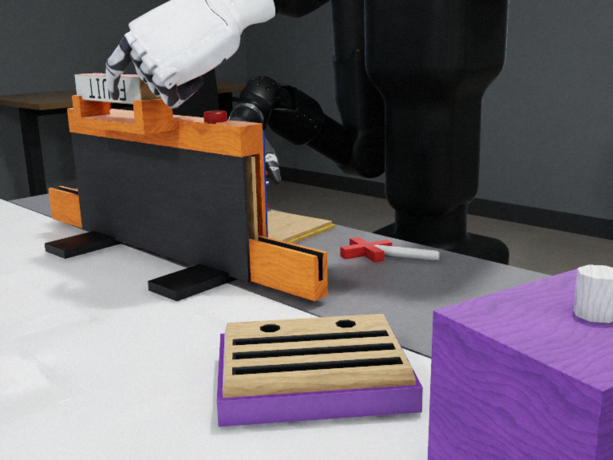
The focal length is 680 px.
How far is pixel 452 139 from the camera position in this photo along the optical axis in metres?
1.071

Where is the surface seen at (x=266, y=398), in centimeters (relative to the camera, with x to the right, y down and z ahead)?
(-2.6, 11.3, 45.4)

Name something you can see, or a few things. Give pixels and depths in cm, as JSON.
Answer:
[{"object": "slotted block", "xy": [330, 350], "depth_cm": 49.8}, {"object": "panel", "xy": [179, 167], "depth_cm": 74.4}, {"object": "cross", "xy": [382, 247], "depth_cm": 80.3}]

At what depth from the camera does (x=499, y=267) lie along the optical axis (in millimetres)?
760

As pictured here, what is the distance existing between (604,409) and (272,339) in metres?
0.271

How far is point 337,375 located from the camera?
461mm

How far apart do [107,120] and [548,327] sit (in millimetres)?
541

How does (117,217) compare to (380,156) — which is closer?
(117,217)

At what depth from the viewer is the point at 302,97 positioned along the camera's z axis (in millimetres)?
1154

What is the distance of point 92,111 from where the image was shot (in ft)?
2.547

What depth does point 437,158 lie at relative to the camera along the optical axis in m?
1.071

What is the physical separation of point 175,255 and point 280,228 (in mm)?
164

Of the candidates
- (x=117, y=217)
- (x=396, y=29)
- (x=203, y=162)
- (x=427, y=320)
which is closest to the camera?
(x=427, y=320)

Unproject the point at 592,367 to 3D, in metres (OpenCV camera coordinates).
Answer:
(0.131, 0.063, 0.311)

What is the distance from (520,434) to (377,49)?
0.813 meters

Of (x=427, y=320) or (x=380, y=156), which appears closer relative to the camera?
(x=427, y=320)

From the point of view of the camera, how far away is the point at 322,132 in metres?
1.169

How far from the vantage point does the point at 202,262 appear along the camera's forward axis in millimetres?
753
